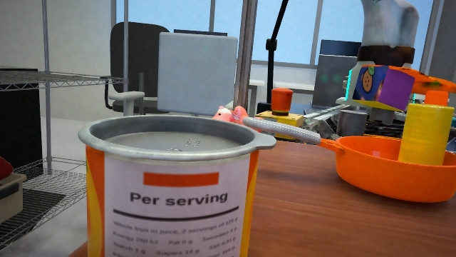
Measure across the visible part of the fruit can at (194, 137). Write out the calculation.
Actual size ~ 6.6 cm
Edges: (78, 137), (274, 137)
Size in pixels = 274 - 78 = 196 px
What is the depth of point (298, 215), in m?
0.172
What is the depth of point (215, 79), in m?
1.598
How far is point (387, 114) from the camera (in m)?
0.578
